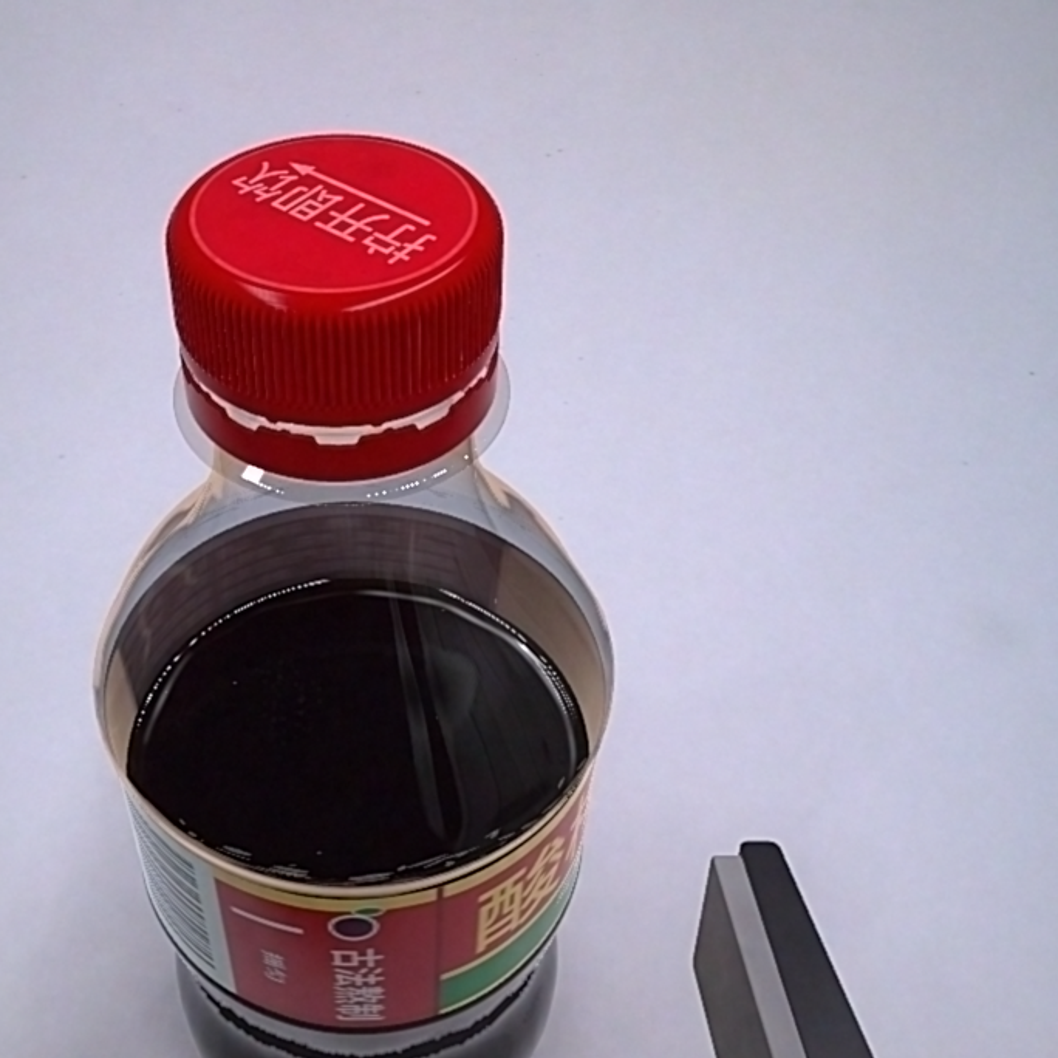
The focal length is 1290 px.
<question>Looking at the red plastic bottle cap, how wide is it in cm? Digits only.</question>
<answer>2.8</answer>
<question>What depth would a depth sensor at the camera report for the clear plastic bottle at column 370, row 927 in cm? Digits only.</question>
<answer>14.3</answer>
